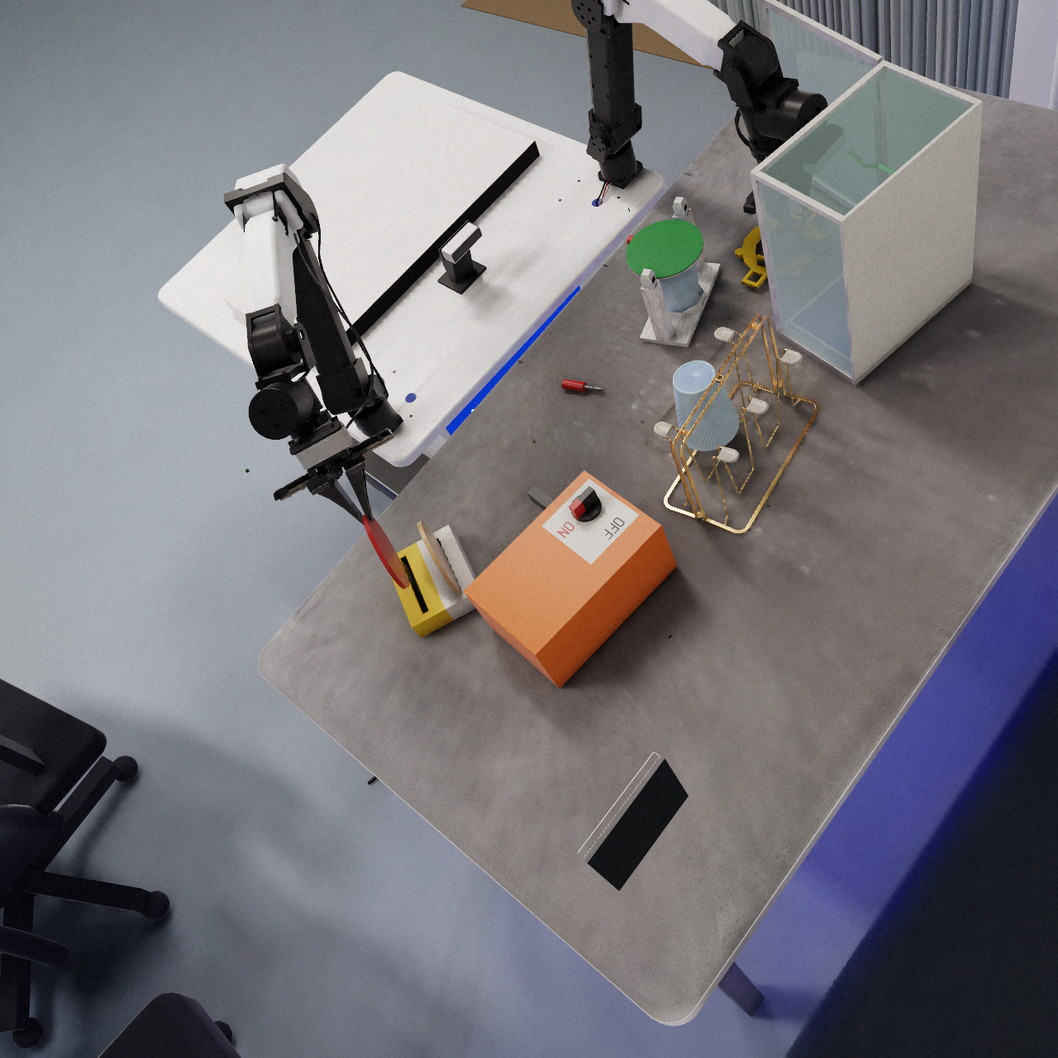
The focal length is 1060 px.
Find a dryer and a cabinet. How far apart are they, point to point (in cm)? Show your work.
Dryer: pixel (565, 623), depth ≈ 127.6 cm
Cabinet: pixel (866, 249), depth ≈ 126.3 cm
Gap across the image ≈ 57.3 cm
Depth gap = 127.6 − 126.3 = 1.3 cm
Distance = √(gap across the image² + depth gap²) = √(57.3² + 1.3²) = 57.3 cm
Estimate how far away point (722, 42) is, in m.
1.32
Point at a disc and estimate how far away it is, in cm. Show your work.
Location: (675, 240)
Opposite edges: (626, 259), (703, 240)
Apparent span = √((703 − 626)² + (259 − 240)²) = 79 px
Real span ≈ 11.1 cm
Depth = focal length × real span / apparent span = 1060 × 11.1 / 79 = 148.9 cm
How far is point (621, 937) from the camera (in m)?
1.18
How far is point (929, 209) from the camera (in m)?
1.30
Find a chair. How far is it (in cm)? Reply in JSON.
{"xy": [32, 840], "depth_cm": 189.1}
